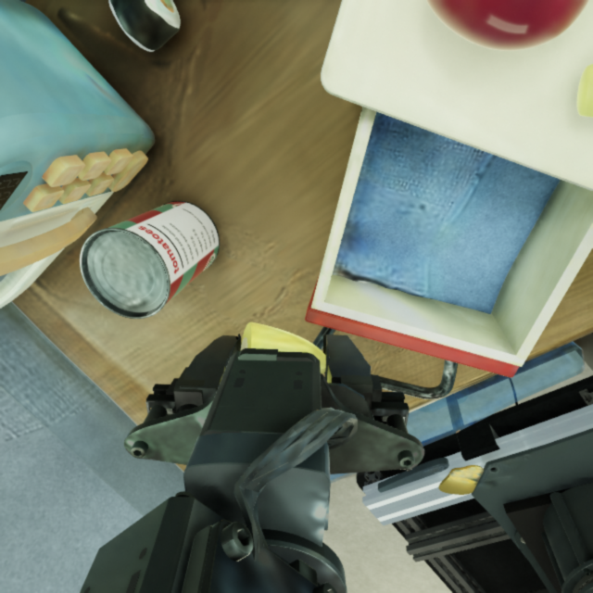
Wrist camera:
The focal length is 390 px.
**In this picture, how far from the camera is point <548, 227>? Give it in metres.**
0.197 metres

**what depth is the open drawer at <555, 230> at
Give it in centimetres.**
19.0 centimetres

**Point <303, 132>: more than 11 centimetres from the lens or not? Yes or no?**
yes

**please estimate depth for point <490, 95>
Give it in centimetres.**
13.9 centimetres

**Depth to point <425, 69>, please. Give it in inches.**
5.5 inches

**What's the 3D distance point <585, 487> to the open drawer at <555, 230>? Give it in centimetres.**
24.4 centimetres

